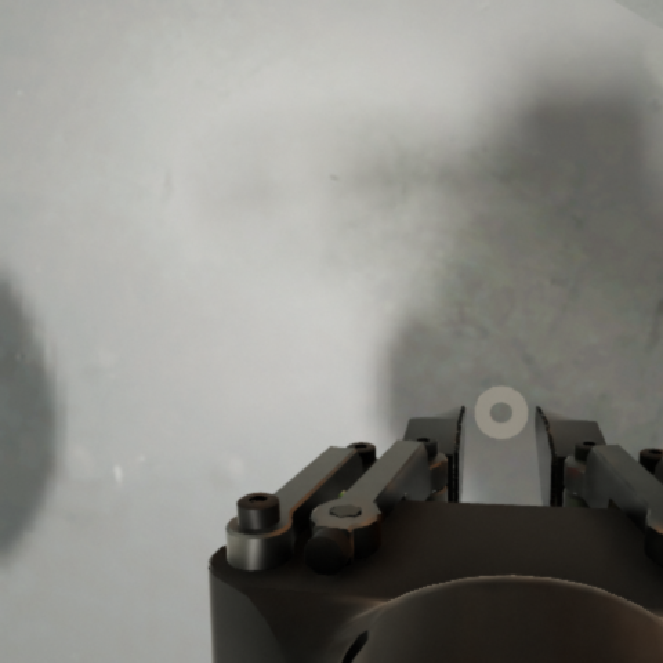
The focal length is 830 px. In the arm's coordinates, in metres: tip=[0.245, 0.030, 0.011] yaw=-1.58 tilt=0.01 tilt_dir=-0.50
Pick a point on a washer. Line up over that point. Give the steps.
Washer: at (520, 405)
Where the gripper would land: (499, 407)
Gap right in the image ≈ 0.006 m
Gap up in the image ≈ 0.002 m
Image right, in the arm's axes = (cos(yaw), sin(yaw)) = (cos(-1.58), sin(-1.58)) = (-0.009, -1.000)
Image up, in the arm's axes = (-sin(yaw), cos(yaw)) = (1.000, -0.009)
Move = gap right × image right + gap up × image up = 0.006 × (-0.009, -1.000) + 0.002 × (1.000, -0.009) = (0.002, -0.006) m
Goal = tip + move = (0.245, 0.030) + (0.002, -0.006) = (0.247, 0.024) m
Length of the move = √(0.002² + (-0.006)²) = 0.006 m
Lined up to begin with (within 0.02 m)? 0.006 < 0.02, so yes
